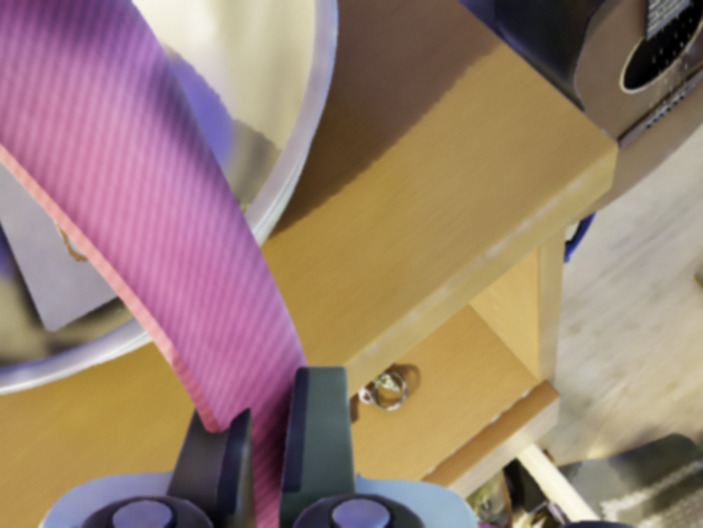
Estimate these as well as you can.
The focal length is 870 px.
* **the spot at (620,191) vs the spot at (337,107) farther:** The spot at (620,191).
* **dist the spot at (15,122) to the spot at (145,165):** 1.6 cm.
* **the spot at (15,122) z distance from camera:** 9.5 cm.
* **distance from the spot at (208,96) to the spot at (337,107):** 4.8 cm.
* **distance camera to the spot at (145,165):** 10.4 cm.
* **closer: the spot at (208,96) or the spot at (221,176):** The spot at (221,176).
